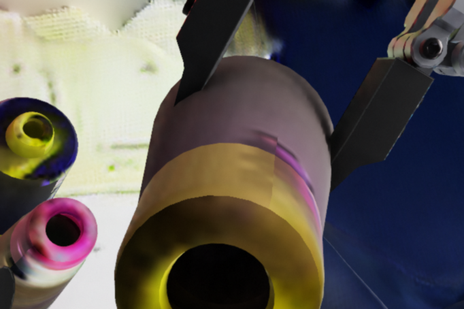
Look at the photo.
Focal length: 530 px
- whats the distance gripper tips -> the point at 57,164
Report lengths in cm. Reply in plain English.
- The point at 57,164 is located 20.5 centimeters from the end effector's fingertips.
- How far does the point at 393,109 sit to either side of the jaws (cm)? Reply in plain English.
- The TCP must translate sideways to align with the point at 393,109, by 3.7 centimeters right.
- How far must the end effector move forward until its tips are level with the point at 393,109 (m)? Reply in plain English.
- Along the tool axis, the point at 393,109 sits beyond the tool tip by 0.063 meters.
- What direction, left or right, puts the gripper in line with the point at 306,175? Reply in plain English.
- Compared with the jaws, the point at 306,175 is off to the right.
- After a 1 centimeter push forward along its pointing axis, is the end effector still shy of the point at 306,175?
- yes
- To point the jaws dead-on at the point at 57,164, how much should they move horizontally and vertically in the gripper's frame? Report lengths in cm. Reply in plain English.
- In the tool frame, pointing the fingers straight at the point at 57,164 calls for a shift of 10.1 centimeters left and 2.3 centimeters down.
